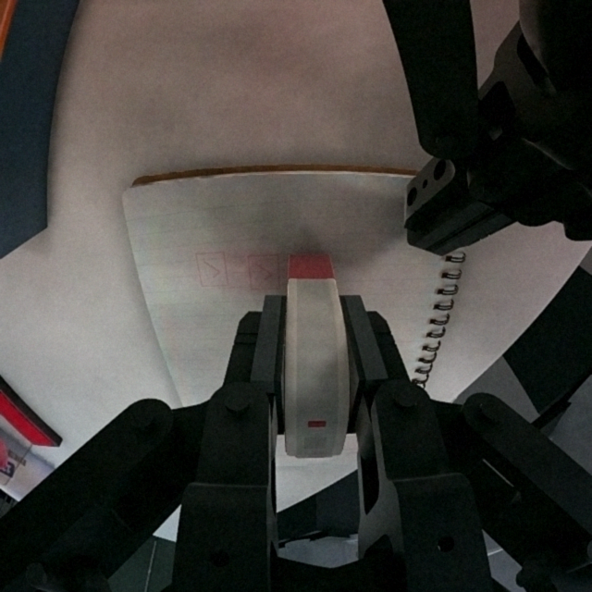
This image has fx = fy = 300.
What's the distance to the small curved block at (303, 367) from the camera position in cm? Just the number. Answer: 7.0
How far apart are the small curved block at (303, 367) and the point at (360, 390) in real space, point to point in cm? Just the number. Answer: 1.5
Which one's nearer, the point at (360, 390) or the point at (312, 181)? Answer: point at (360, 390)
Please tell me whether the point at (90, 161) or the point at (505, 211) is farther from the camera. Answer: point at (90, 161)
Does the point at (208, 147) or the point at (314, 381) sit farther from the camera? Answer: point at (208, 147)
